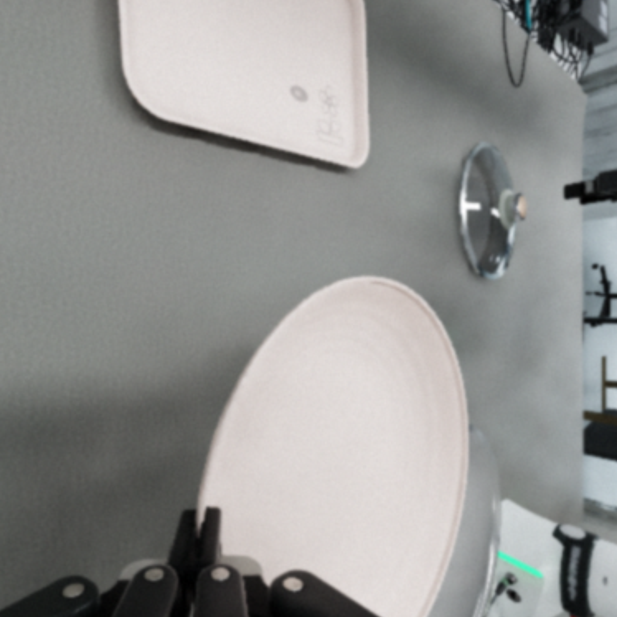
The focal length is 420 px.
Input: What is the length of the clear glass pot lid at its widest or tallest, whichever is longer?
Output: 243 mm
